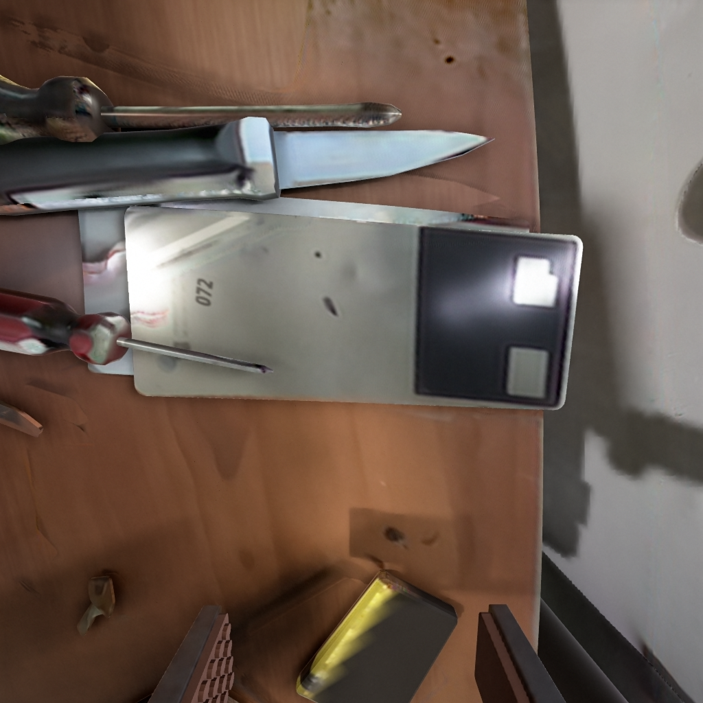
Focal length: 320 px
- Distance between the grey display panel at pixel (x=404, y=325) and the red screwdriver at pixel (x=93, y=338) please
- approx 10.0 cm
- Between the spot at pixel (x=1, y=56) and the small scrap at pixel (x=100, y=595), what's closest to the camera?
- The spot at pixel (x=1, y=56) sits closer.
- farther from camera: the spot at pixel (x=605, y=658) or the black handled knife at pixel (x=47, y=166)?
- That would be the spot at pixel (x=605, y=658).
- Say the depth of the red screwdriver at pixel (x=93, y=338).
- Estimated at 9.8 cm.
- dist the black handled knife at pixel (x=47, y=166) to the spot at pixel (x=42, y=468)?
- Somewhere around 11.1 cm.
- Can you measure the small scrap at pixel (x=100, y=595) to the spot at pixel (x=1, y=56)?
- Around 19.9 cm, point to point.
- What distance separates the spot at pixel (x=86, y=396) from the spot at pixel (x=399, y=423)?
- Looks like 12.0 cm.
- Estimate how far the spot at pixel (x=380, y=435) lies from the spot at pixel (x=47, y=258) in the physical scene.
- I get 13.7 cm.
